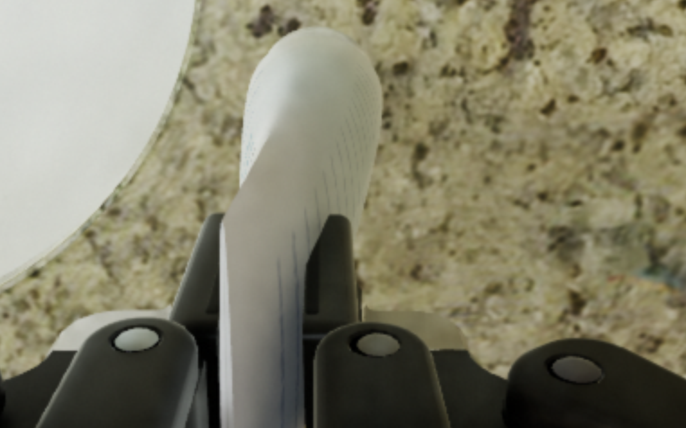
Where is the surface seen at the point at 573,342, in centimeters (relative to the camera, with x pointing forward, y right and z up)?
(8.3, 2.3, -1.3)

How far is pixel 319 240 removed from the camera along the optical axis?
0.378ft

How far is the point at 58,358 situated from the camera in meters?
0.091

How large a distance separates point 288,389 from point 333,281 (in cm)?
1.4

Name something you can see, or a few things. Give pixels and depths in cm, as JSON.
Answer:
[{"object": "white squeeze tube", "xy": [323, 153], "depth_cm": 12.5}]

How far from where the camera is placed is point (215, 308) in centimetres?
9.6

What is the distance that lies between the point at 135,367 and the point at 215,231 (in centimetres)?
4.0

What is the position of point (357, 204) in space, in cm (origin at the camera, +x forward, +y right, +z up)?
(15.7, 0.3, 0.2)

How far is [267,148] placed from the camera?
0.306ft

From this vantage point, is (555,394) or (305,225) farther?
(305,225)

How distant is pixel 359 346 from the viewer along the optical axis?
83mm

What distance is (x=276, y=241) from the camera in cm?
9.1

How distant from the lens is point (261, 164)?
0.088 meters

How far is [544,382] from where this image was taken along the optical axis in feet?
0.251

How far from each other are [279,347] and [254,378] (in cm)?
1.1
